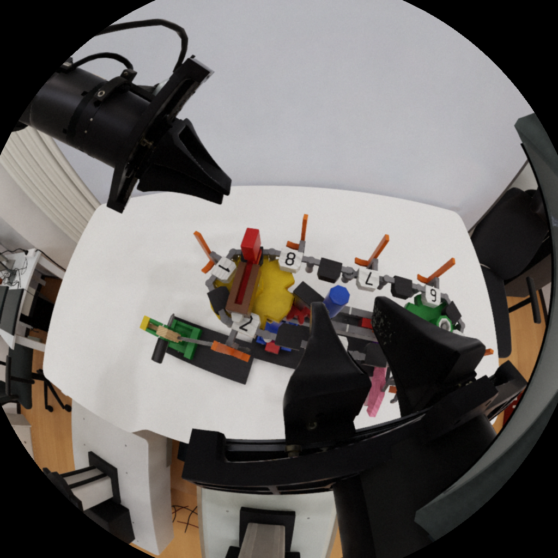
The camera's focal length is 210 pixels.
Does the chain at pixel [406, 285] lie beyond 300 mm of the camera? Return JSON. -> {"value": false}
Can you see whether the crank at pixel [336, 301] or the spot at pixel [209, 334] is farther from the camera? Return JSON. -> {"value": "spot at pixel [209, 334]"}
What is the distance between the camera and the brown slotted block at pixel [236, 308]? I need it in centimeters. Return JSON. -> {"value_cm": 16.6}
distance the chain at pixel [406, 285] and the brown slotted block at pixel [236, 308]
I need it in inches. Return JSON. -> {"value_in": 6.6}
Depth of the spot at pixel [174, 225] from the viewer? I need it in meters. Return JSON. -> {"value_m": 0.446}
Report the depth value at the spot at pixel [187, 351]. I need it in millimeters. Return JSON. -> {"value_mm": 308}
